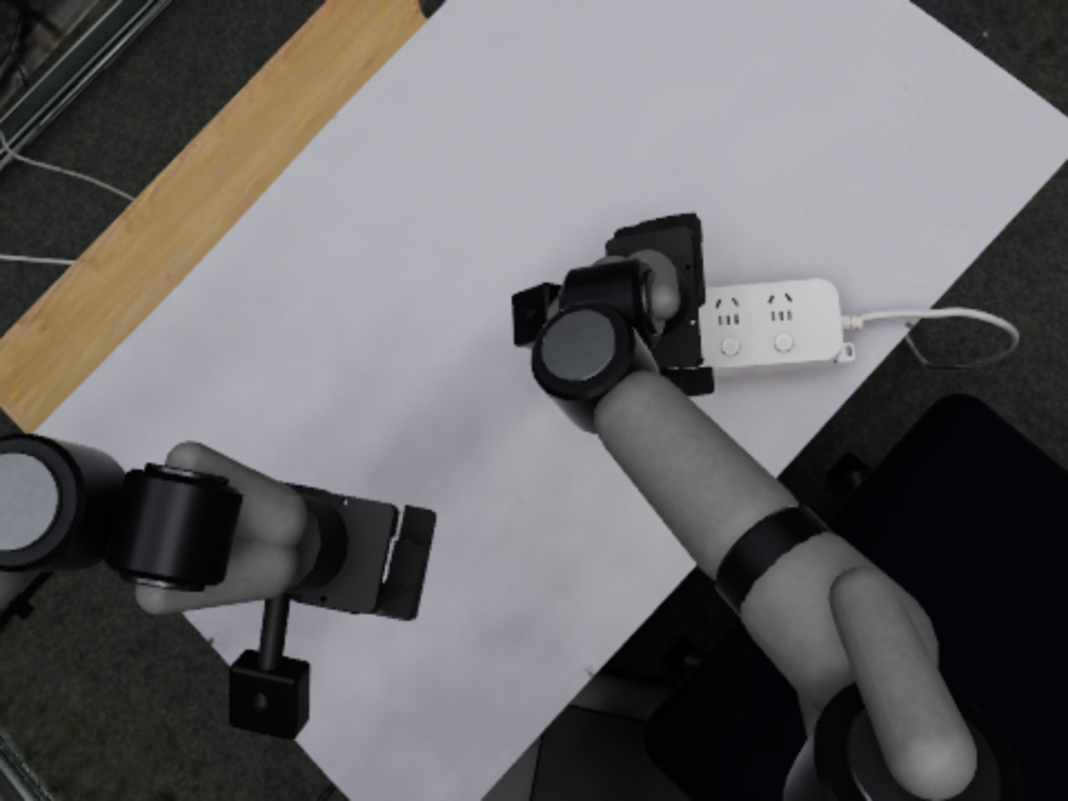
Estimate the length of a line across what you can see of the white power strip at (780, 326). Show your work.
Real span ≈ 7.1 cm
Opposite edges: (777, 282), (784, 371)
Apparent span = √((784 − 777)² + (371 − 282)²) = 89 px
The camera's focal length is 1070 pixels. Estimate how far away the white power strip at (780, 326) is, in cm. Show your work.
Distance from the camera = focal length × real span ÷ apparent span = 1070 × 7.1 ÷ 89 = 85.4 cm
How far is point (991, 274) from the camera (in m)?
1.531
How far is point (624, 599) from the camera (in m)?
0.860
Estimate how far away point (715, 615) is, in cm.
150.2
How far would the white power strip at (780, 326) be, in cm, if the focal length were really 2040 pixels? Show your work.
Distance from the camera = focal length × real span ÷ apparent span = 2040 × 7.1 ÷ 89 = 162.7 cm
